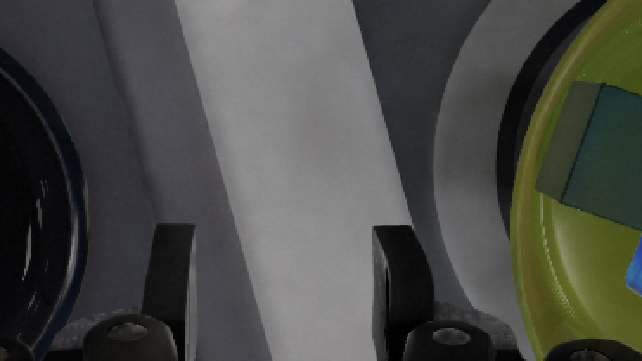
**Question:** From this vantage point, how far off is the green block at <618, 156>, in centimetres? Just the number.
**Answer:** 23.8

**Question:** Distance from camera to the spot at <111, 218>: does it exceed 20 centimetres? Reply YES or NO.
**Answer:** YES

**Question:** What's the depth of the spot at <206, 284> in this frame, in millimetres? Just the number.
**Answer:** 266

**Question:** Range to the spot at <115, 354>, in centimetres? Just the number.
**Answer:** 15.6

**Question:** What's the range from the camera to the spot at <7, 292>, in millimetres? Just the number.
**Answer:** 322

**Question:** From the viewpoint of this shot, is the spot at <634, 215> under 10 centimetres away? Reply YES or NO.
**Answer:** NO

